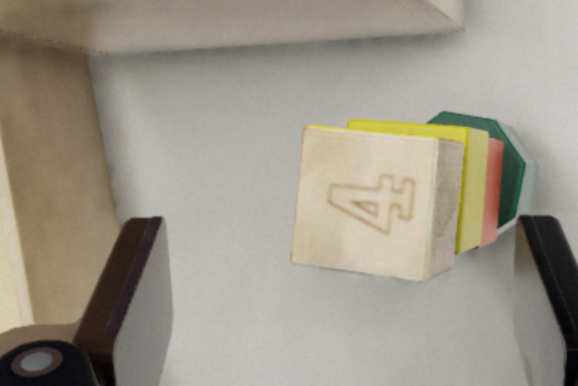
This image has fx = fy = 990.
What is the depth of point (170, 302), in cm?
16.2
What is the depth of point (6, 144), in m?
0.304
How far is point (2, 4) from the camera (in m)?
0.258
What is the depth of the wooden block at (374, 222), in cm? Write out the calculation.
True size ~ 2.9 cm
Edge pixels: (370, 276), (383, 132)
Size in pixels = sqrt((383 - 370)**2 + (276 - 132)**2) = 145 px
Depth = focal length * true size / size in pixels = 990 * 2.9 / 145 = 19.8 cm
